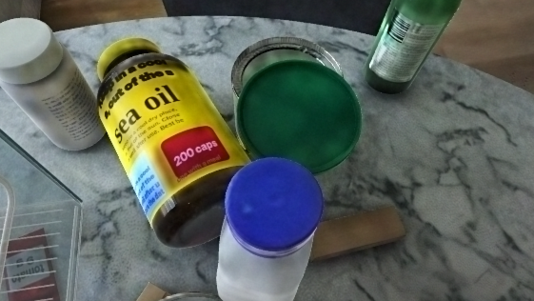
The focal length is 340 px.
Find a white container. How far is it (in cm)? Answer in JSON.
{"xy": [69, 110], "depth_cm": 25.4}
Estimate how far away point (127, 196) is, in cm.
27.7
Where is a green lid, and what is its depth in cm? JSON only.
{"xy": [311, 131], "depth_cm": 23.0}
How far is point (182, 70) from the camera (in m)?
0.245
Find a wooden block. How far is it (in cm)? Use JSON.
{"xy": [368, 222], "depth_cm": 25.8}
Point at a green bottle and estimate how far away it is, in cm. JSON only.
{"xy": [415, 6], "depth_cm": 25.0}
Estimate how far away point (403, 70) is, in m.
0.300
